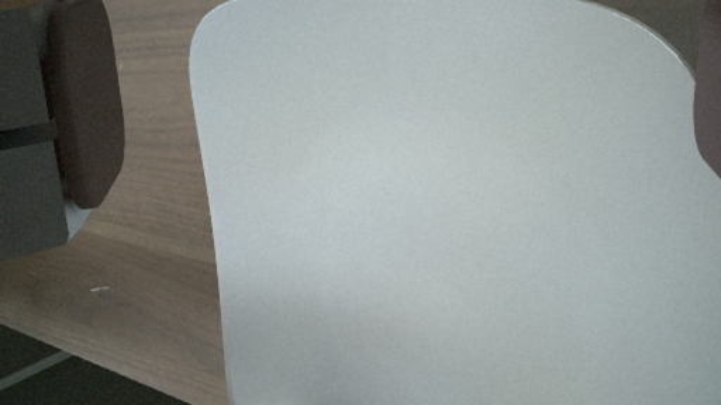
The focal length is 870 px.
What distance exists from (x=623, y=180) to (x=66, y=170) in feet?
0.536

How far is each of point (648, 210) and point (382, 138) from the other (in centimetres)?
10.0

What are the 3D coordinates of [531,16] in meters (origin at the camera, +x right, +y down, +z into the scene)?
(0.046, -0.051, 0.236)

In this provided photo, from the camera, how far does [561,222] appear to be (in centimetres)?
26.4

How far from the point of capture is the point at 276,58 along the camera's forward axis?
311mm

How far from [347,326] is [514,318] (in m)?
0.080

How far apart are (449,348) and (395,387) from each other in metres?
0.036

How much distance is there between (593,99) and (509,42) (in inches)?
1.19

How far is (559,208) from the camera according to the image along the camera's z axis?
0.861ft

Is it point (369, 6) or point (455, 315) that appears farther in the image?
point (455, 315)

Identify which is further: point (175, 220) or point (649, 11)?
point (175, 220)

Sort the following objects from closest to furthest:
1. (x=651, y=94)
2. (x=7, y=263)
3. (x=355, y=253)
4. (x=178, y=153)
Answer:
1. (x=651, y=94)
2. (x=355, y=253)
3. (x=178, y=153)
4. (x=7, y=263)

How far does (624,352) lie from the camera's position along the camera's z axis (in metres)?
0.259

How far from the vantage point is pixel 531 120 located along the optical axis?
256 mm

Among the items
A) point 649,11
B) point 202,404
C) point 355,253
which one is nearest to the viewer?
point 649,11

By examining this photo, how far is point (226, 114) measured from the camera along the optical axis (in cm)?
33.6

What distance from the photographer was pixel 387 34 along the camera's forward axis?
10.98 inches

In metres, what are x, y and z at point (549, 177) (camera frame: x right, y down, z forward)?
(0.057, -0.007, 0.261)

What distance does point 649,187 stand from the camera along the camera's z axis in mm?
232

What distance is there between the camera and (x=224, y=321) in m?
0.373

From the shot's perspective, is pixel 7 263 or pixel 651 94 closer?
pixel 651 94

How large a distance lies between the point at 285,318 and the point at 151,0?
0.722 ft

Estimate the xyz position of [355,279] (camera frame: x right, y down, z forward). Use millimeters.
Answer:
(-2, 29, 333)
